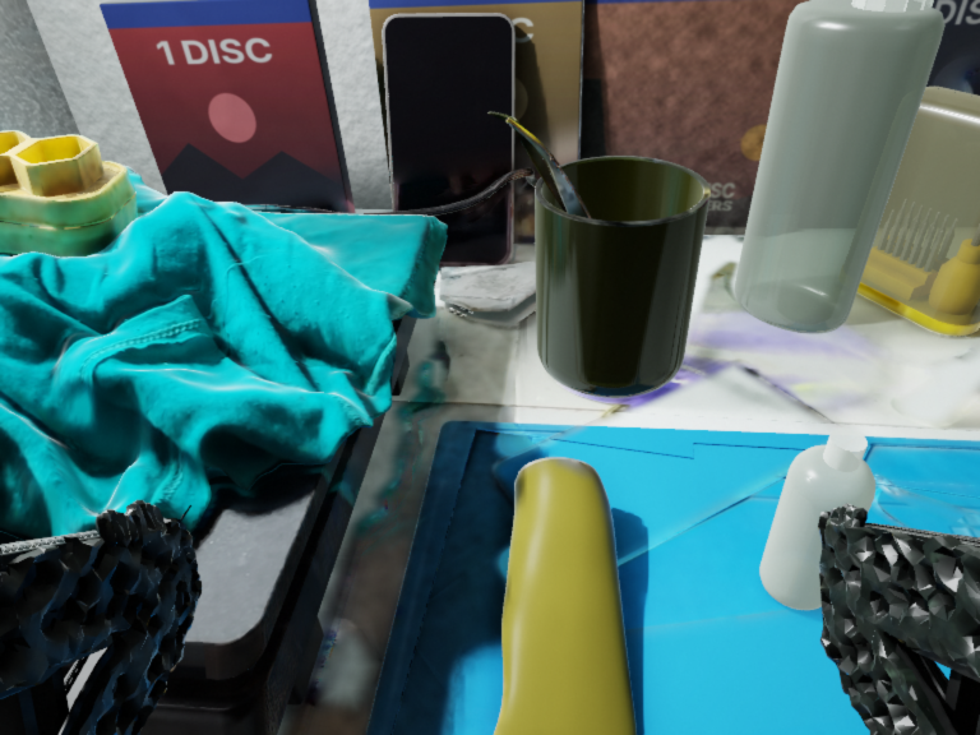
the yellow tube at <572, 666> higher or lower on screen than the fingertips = lower
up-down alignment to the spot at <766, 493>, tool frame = down 7.4 cm
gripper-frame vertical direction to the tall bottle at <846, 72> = up
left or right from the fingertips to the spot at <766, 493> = right
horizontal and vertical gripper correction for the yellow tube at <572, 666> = right 2.5 cm and down 9.8 cm
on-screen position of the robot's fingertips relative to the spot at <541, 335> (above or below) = below
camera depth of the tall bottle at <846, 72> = 30.5 cm
